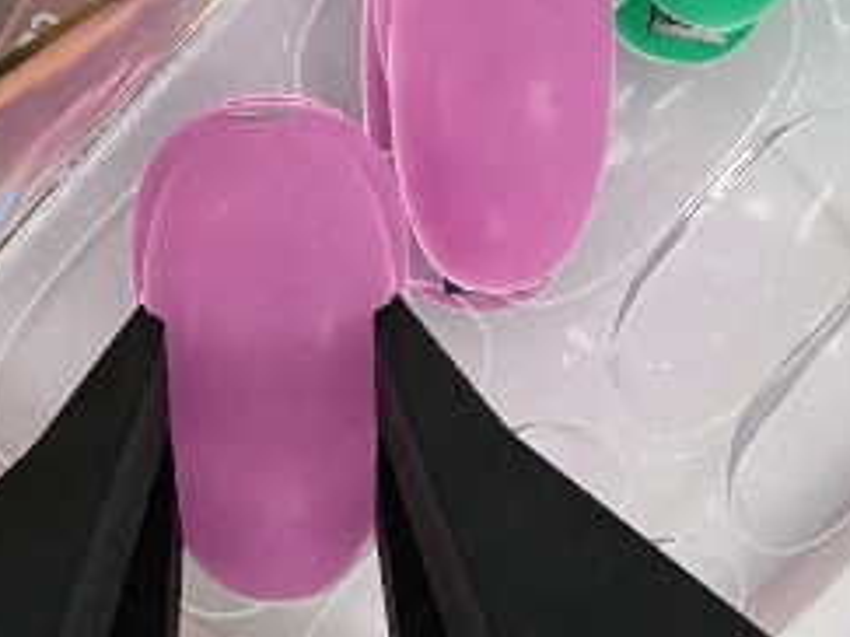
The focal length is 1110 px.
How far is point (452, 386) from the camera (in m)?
0.091
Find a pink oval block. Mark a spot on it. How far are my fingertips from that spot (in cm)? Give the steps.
Where the fingertips would meet: pixel (271, 337), depth ≈ 11.9 cm
Pink oval block: pixel (232, 285), depth ≈ 10.5 cm
Forward = object depth - fingertip depth = 10.5 - 11.9 = -1.4 cm
Right of the fingertips ≈ -0.3 cm
Down from the fingertips ≈ -0.6 cm
Total distance = sqrt(forward^2 + right^2 + down^2) = sqrt((-1.4)^2 + (-0.3)^2 + (-0.6)^2) = 1.6 cm
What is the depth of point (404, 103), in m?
0.125
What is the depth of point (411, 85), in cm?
12.3
